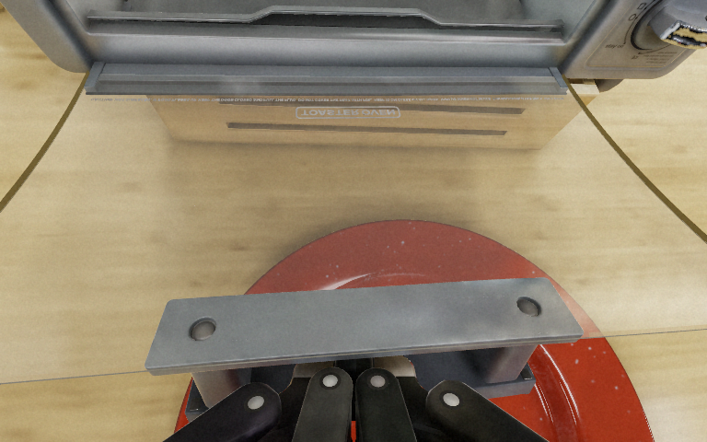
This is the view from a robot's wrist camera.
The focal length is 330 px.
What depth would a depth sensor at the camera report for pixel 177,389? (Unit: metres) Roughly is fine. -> 0.19 metres
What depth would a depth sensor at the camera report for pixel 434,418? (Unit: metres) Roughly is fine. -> 0.08 metres
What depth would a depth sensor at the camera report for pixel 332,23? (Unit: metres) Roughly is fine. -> 0.20 metres
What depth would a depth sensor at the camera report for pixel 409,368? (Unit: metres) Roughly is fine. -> 0.10 metres
